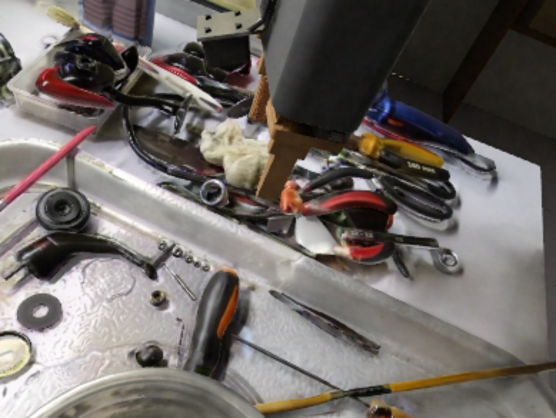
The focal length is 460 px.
Range to the red black pliers seen at (310, 232) (centimeters)?
=> 36.8 centimetres
What depth would a depth sensor at the camera report for the surface at (145, 145) (centimeters)?
=> 39.4 centimetres
The surface at (39, 172) — depth (centimeters)?
=> 31.5 centimetres
